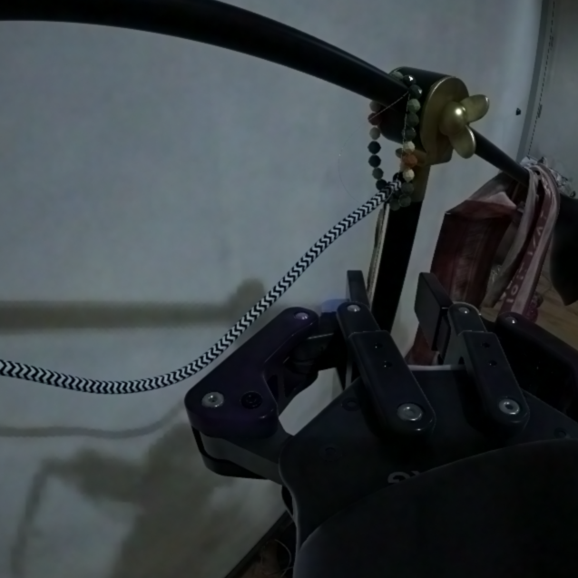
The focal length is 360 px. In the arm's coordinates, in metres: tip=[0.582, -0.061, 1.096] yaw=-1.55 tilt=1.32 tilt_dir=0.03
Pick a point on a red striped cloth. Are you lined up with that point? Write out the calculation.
Red striped cloth: pixel (465, 226)
Spot straight below the gripper: (328, 563)
Gap right in the picture ~ 0.129 m
Gap up in the picture ~ 0.212 m
Picture right, in the arm's axes = (cos(yaw), sin(yaw)) = (cos(-1.55), sin(-1.55)) = (0.021, -1.000)
Picture up, in the arm's axes = (-sin(yaw), cos(yaw)) = (1.000, 0.021)
Move = gap right * picture right + gap up * picture up = 0.129 * (0.021, -1.000) + 0.212 * (1.000, 0.021) = (0.215, -0.125) m
New position = tip + move = (0.582, -0.061) + (0.215, -0.125) = (0.797, -0.186) m
Length of the move = sqrt(0.215**2 + (-0.125)**2) = 0.249 m
Lined up (within 0.02 m)? 0.249 >= 0.02, so no
